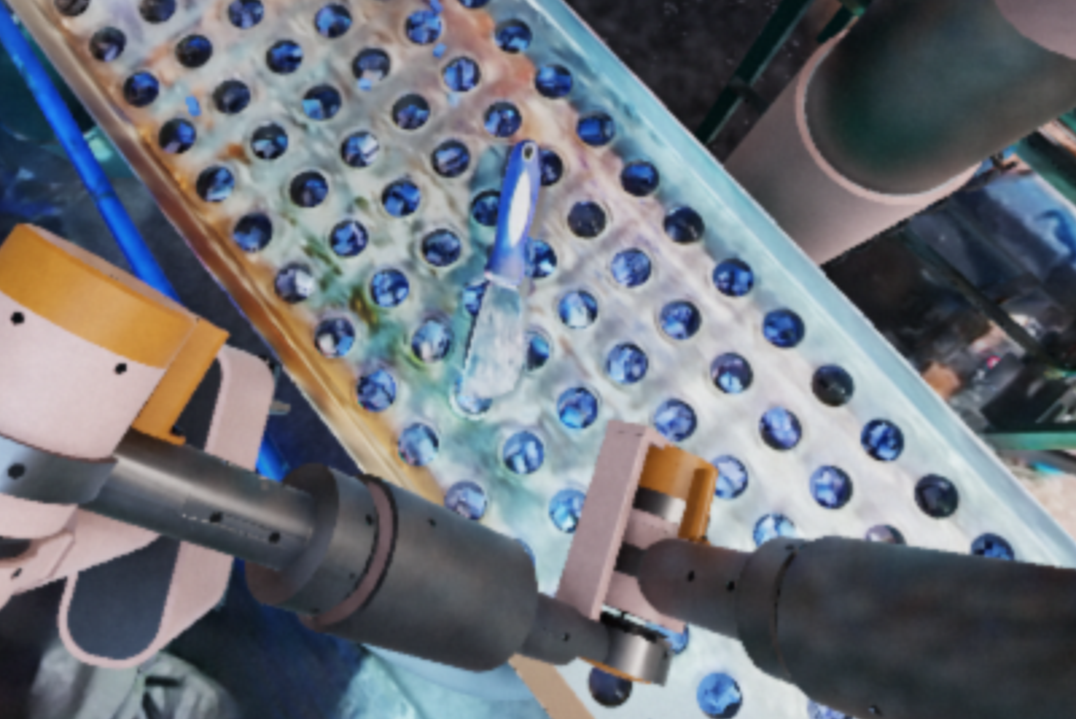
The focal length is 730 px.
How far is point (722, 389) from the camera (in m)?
0.589
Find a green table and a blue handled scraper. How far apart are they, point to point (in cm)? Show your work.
Green table: pixel (1018, 394), depth ≈ 133.0 cm
Blue handled scraper: pixel (488, 367), depth ≈ 58.3 cm
Difference across the image ≈ 96.9 cm
Depth difference = 133.0 - 58.3 = 74.7 cm
Straight-line distance = sqrt(difference across the image^2 + depth difference^2) = sqrt(96.9^2 + 74.7^2) = 122.4 cm
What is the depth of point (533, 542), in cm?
56.4
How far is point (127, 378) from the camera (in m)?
0.197
